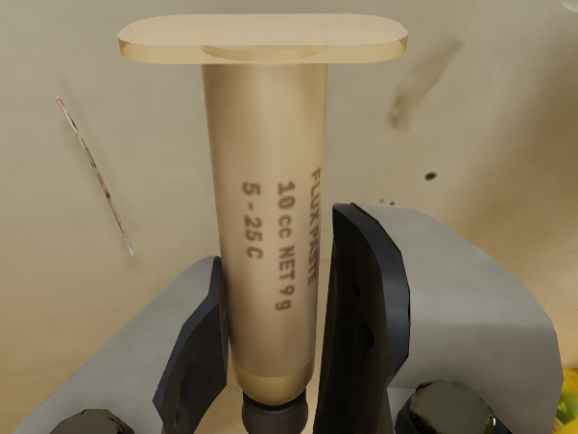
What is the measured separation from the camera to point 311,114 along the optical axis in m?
0.07

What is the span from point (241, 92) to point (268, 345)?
1.90 inches

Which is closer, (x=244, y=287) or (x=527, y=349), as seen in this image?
(x=527, y=349)

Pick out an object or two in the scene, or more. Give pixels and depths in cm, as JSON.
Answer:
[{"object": "beige flux syringe", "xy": [258, 69], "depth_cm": 5.9}]

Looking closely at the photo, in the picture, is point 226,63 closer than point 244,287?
Yes

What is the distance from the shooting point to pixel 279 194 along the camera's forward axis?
7.0 cm

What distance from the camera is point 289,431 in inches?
4.22

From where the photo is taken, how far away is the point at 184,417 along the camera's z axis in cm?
7.4

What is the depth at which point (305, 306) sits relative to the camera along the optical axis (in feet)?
0.28

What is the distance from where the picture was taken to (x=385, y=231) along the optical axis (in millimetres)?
61

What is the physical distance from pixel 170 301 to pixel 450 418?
4.9cm

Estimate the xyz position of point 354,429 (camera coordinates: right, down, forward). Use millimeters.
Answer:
(11, 36, 79)

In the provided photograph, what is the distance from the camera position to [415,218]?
0.212 feet

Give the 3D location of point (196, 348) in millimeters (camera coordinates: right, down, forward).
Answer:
(-15, 21, 75)

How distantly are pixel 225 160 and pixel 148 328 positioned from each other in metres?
0.03

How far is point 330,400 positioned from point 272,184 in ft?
0.15

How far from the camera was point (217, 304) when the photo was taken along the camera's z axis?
7.7 centimetres
